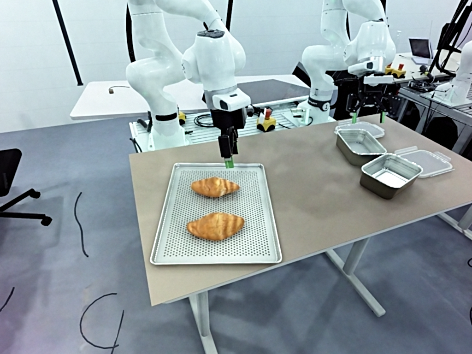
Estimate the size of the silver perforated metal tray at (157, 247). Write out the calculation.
True size ≈ 31.3 cm
Edges: (161, 213), (273, 213)
Size in the image = 273 - 161 = 112 px
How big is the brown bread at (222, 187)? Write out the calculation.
True size ≈ 14.9 cm
Edges: (190, 187), (240, 187)
Size in the image = 240 - 190 = 50 px
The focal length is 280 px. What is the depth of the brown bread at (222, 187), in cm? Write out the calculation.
Distance = focal length * true size / size in the image = 280 * 14.9 / 50 = 83.4 cm
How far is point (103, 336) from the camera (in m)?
1.335
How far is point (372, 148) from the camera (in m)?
1.053
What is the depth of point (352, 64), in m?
1.032
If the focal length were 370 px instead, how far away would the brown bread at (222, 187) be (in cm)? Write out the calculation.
Distance = focal length * true size / size in the image = 370 * 14.9 / 50 = 110.3 cm
